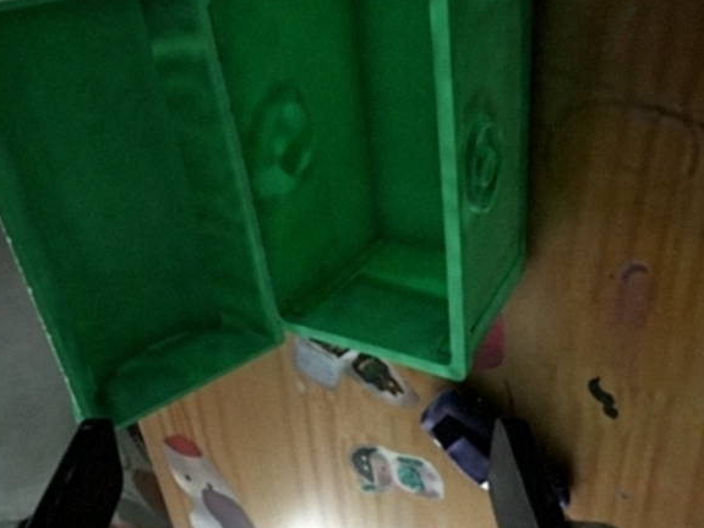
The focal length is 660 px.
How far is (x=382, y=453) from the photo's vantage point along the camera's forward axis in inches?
14.63

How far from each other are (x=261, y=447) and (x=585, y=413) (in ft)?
0.752

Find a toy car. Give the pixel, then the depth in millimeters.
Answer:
(468, 436), 302 millimeters

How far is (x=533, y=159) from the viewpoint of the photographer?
0.797 ft

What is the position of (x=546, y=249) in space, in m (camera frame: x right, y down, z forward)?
(0.075, -0.006, 0.257)

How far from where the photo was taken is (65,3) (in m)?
0.190

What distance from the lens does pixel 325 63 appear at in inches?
9.48

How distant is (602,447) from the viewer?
288 millimetres

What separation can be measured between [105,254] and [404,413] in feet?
0.610

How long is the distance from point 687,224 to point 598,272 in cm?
3.7

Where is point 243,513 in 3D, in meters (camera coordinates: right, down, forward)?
(-0.082, 0.187, 0.496)

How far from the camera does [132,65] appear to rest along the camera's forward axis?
0.667 ft

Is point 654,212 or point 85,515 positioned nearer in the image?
point 85,515

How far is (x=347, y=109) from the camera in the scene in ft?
0.846

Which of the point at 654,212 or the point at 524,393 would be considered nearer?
the point at 654,212

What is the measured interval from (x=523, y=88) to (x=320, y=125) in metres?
0.074

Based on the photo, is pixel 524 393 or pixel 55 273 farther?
pixel 524 393

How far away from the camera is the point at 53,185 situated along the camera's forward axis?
0.200 m
